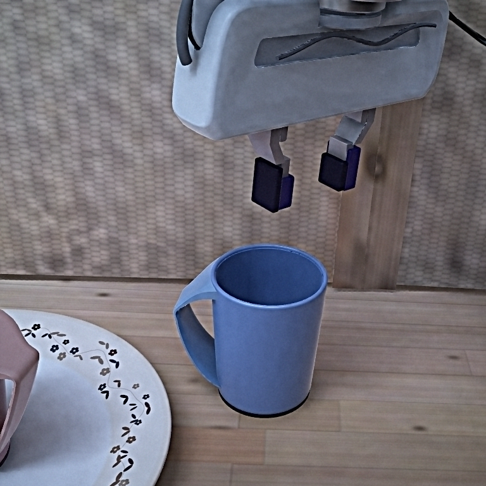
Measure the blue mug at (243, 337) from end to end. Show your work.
True size: about 12.0 cm
Edges: (232, 409), (258, 244)
Size in the image = sqrt((258 - 232)^2 + (409 - 244)^2) = 167 px
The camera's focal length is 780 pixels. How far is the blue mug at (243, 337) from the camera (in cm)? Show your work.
Distance = focal length * true size / size in the image = 780 * 12.0 / 167 = 56.0 cm
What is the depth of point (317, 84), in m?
0.458
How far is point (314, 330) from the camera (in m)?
0.534
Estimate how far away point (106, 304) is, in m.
0.657
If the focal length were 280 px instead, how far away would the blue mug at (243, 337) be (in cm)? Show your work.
Distance = focal length * true size / size in the image = 280 * 12.0 / 167 = 20.1 cm
